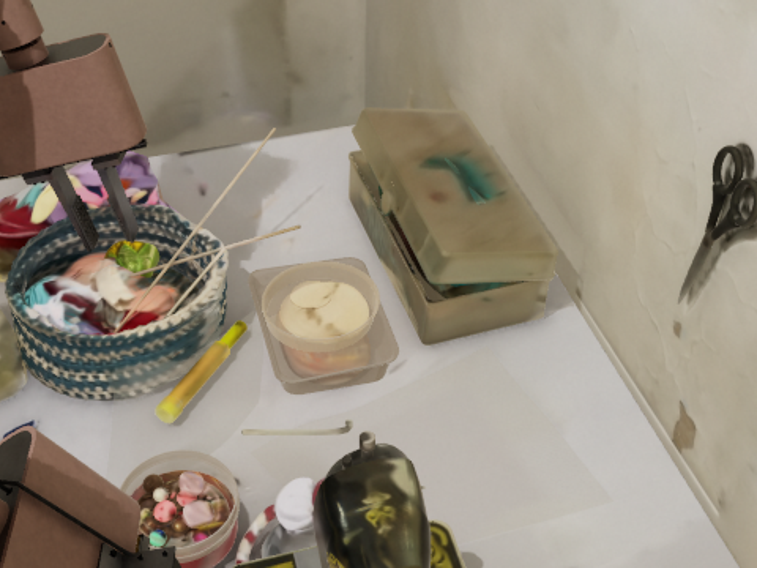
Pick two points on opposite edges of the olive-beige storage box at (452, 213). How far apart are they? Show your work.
Physical size ≈ 16.8 cm
Opposite edges: (376, 252), (513, 183)
Size in pixels = sqrt((513 - 376)^2 + (252 - 183)^2) = 153 px
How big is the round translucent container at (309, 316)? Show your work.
Physical size ≈ 11.7 cm
Opposite edges: (261, 306), (378, 306)
Size in pixels = 378 - 261 = 117 px
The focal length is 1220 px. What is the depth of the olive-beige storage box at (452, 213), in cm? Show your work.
Distance = focal length * physical size / size in pixels = 1220 * 16.8 / 153 = 134.0 cm
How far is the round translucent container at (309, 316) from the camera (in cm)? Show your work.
Distance = focal length * physical size / size in pixels = 1220 * 11.7 / 117 = 122.0 cm
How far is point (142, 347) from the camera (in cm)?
114.0
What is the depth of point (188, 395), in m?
1.16
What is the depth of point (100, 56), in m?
1.05
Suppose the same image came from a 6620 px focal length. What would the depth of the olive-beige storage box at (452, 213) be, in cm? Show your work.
Distance = focal length * physical size / size in pixels = 6620 * 16.8 / 153 = 726.9 cm
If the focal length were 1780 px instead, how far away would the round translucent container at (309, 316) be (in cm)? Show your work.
Distance = focal length * physical size / size in pixels = 1780 * 11.7 / 117 = 178.0 cm
